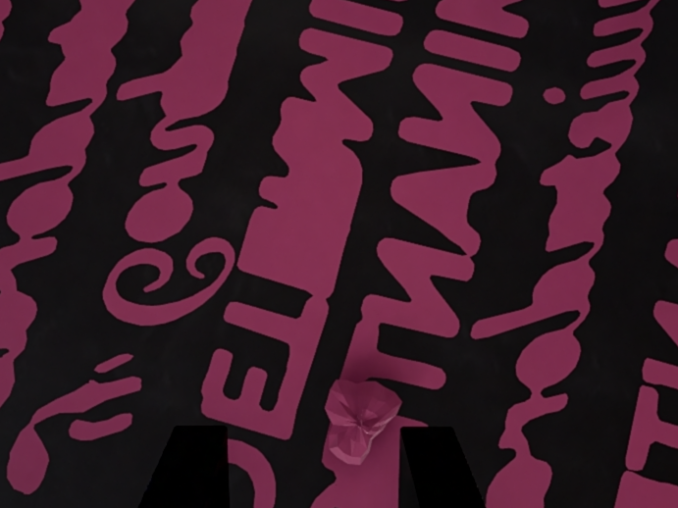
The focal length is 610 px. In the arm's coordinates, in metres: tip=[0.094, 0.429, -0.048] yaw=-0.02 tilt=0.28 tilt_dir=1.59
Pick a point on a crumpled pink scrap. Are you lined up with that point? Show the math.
Crumpled pink scrap: at (357, 404)
Spot straight below the gripper: (318, 404)
Error right in the image ~ 0.008 m
Error up in the image ~ 0.002 m
Image right, in the arm's axes = (cos(yaw), sin(yaw)) = (cos(-0.02), sin(-0.02)) = (1.000, -0.020)
Image up, in the arm's axes = (-sin(yaw), cos(yaw)) = (0.020, 1.000)
Move = error right * image right + error up * image up = 0.008 * (1.000, -0.020) + 0.002 * (0.020, 1.000) = (0.008, 0.002) m
Goal = tip + move = (0.094, 0.429) + (0.008, 0.002) = (0.102, 0.431) m
Length of the move = sqrt(0.008**2 + 0.002**2) = 0.008 m
Lined up (within 0.02 m)? 0.008 < 0.02, so yes
